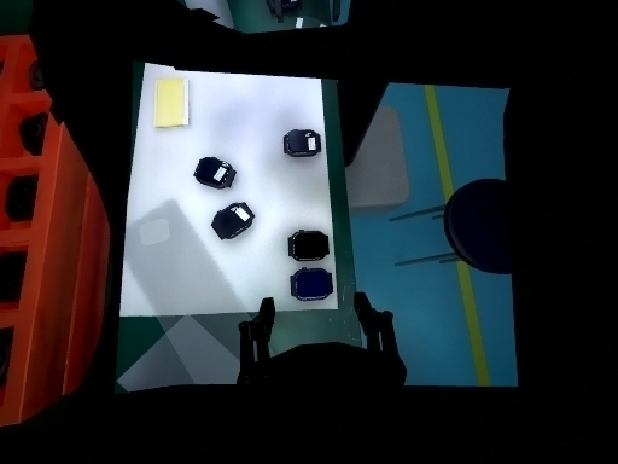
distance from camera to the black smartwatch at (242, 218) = 26.5 cm
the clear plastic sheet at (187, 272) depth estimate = 26.4 cm
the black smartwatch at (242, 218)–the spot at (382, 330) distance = 21.1 cm
